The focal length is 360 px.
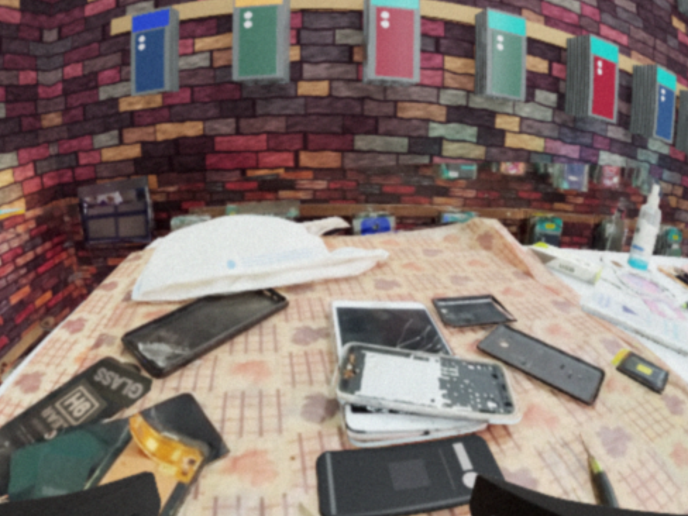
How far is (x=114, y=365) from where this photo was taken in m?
0.271

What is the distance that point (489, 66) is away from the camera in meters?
0.684

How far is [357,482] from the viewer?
0.185 metres

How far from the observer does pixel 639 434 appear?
0.204 metres

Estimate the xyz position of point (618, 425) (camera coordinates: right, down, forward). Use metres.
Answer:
(0.235, 0.136, 0.219)

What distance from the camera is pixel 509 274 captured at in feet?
1.633

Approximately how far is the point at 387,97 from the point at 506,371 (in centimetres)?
70.1

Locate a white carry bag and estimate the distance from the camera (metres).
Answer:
[217,246], 0.481 metres

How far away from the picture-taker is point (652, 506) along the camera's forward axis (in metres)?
0.141

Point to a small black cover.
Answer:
(477, 308)

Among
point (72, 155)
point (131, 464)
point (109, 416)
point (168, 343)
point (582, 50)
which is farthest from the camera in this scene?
point (72, 155)

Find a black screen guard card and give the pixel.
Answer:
(109, 398)

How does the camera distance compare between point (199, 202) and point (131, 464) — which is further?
point (199, 202)

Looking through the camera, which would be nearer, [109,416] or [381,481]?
[381,481]

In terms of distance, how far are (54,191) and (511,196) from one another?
1.287 metres

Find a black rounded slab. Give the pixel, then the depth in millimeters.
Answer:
(440, 468), 195 millimeters

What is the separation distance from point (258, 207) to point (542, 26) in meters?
0.886

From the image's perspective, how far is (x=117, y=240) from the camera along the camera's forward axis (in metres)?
0.849

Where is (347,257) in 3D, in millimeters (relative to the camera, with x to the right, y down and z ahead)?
(5, -1, 499)

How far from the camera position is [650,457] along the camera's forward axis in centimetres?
18.0

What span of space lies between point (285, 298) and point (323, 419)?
0.179 m
